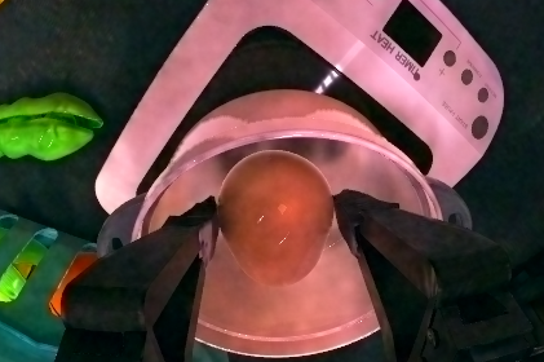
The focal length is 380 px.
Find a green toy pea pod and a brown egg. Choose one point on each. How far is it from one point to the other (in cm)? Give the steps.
Green toy pea pod: at (3, 137), depth ≈ 16.8 cm
Brown egg: at (268, 188), depth ≈ 12.6 cm
Gap across the image ≈ 14.2 cm
Depth gap = 16.8 − 12.6 = 4.2 cm
Distance = √(gap across the image² + depth gap²) = √(14.2² + 4.2²) = 14.8 cm
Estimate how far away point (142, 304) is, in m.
0.07
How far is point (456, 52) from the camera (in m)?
0.16
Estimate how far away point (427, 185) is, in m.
0.12
